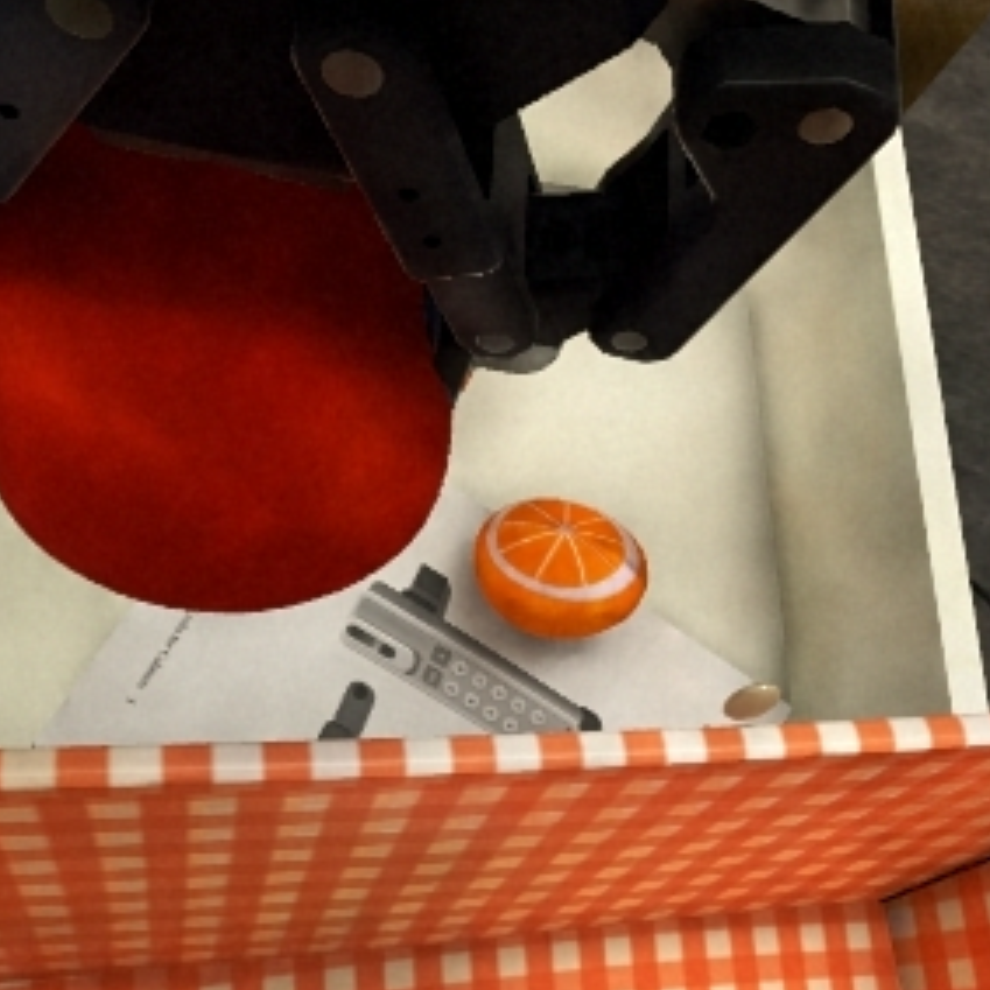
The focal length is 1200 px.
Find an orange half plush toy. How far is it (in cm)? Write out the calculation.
Location: (526, 547)
Endpoints: (476, 568), (646, 568)
Apparent size = 646 − 476 = 170 px
True size ≈ 5.6 cm
Distance = focal length × true size ÷ apparent size = 1200 × 5.6 ÷ 170 = 39.5 cm
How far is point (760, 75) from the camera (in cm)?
12.2
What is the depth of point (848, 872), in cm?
22.1
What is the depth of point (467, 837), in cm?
16.0
